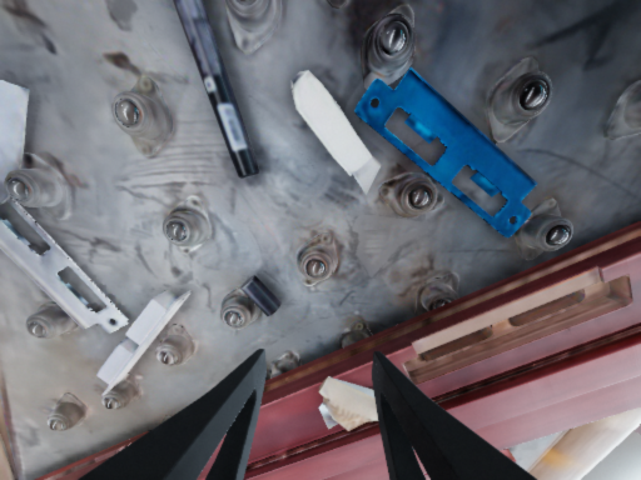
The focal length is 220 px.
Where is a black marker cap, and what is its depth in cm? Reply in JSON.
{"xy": [262, 293], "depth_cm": 16.6}
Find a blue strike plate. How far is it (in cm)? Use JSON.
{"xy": [500, 168], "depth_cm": 14.6}
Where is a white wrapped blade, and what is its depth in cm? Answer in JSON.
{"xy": [342, 141], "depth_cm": 14.1}
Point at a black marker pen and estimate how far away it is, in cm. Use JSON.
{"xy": [210, 78], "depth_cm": 12.2}
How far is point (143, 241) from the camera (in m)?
0.169
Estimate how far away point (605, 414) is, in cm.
16.2
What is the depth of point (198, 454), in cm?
4.8
